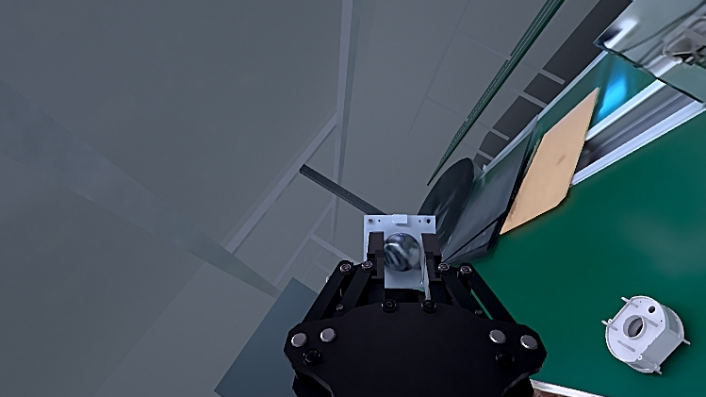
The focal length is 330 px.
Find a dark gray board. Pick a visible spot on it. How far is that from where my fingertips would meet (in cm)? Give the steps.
Where the fingertips would meet: pixel (402, 242), depth ~ 18.3 cm
Dark gray board: pixel (493, 192), depth ~ 116.5 cm
Forward = object depth - fingertip depth = 116.5 - 18.3 = 98.2 cm
Right of the fingertips ~ 41.4 cm
Down from the fingertips ~ 3.9 cm
Distance = sqrt(forward**2 + right**2 + down**2) = sqrt(98.2**2 + 41.4**2 + 3.9**2) = 106.6 cm
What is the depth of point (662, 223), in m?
0.424
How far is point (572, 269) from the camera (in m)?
0.547
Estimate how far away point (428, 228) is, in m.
0.192
